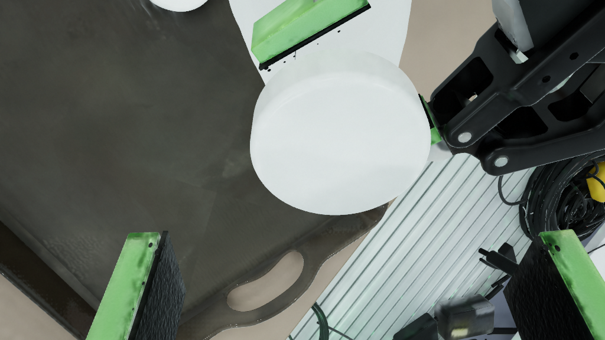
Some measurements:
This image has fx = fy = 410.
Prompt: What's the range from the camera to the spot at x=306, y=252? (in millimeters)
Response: about 401 mm

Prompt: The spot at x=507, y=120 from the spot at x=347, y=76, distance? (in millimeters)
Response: about 94 mm

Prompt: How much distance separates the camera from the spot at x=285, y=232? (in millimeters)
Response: about 394 mm

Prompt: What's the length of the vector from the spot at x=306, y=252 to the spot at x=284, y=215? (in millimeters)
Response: about 45 mm

